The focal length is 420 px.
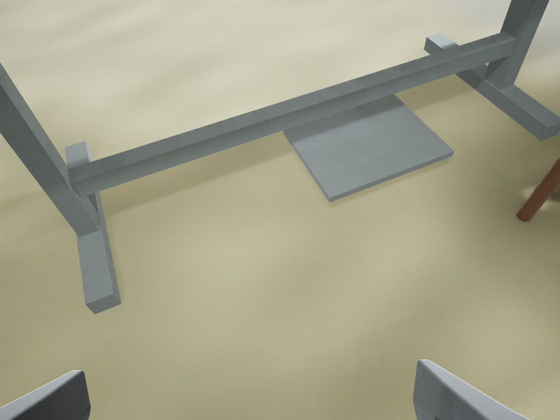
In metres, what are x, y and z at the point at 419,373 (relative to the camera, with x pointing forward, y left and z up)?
(0.110, -0.037, -0.043)

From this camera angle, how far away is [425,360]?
109 millimetres

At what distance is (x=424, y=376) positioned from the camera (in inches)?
4.17

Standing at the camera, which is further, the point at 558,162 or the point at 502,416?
the point at 558,162

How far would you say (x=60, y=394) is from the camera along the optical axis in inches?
3.92

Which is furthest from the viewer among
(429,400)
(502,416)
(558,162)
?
(558,162)

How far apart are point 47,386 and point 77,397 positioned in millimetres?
11

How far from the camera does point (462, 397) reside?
0.085 metres

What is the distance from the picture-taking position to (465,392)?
0.088 meters

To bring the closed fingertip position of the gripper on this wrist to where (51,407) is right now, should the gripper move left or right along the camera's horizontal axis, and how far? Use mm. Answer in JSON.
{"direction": "left", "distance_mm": 44}

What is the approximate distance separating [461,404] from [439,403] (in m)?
0.011

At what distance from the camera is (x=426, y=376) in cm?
10.4

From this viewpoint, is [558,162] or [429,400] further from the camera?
[558,162]

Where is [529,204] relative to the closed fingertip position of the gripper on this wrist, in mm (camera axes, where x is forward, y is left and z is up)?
(692, -489, 58)

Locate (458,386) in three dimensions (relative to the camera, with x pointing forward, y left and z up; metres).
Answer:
(0.091, -0.039, -0.038)

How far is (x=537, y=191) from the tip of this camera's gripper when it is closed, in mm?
830

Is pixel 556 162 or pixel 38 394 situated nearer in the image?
pixel 38 394

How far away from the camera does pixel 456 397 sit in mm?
88

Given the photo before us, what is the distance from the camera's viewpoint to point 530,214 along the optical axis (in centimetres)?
81.9

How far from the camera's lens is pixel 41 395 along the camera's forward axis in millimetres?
94

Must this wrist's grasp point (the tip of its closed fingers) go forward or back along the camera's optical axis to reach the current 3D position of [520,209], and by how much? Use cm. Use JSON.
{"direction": "forward", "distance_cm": 71.9}

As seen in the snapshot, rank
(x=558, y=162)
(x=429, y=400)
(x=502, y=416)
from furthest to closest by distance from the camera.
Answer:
(x=558, y=162), (x=429, y=400), (x=502, y=416)

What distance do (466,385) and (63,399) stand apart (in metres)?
0.094

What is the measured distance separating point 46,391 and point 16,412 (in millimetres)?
11

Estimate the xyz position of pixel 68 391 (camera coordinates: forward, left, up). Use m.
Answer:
(0.103, 0.052, -0.045)
